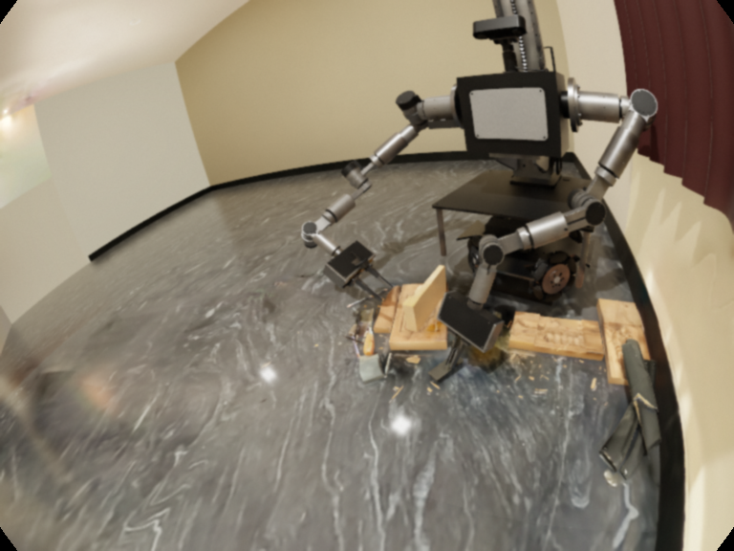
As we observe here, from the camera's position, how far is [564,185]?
2.979 ft

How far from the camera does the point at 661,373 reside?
49.1cm

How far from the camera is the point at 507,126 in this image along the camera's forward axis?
2.295ft

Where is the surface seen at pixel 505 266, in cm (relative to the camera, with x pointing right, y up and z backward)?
(42.9, 2.8, -88.8)

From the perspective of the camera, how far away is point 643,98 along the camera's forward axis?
422 millimetres

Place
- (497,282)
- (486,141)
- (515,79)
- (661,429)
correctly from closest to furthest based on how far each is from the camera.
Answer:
(661,429)
(515,79)
(486,141)
(497,282)

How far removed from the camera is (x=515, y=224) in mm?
913

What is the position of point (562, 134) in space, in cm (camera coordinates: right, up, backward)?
(51.3, 37.0, -63.2)

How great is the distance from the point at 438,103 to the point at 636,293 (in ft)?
3.073

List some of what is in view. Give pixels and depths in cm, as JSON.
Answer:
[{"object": "dark grey rolled sheets", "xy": [641, 400], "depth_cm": 46.2}, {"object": "light wooden carving block", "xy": [430, 296], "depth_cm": 94.2}, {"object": "light wooden carved board", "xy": [538, 334], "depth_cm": 79.0}]

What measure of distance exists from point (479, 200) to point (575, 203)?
0.338 m

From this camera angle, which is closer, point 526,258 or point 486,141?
point 486,141

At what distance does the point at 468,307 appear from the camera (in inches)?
26.97

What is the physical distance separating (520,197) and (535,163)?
155 millimetres

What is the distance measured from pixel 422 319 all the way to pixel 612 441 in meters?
0.639

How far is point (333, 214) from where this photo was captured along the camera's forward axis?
39.72 inches

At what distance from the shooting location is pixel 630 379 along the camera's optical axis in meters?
0.520
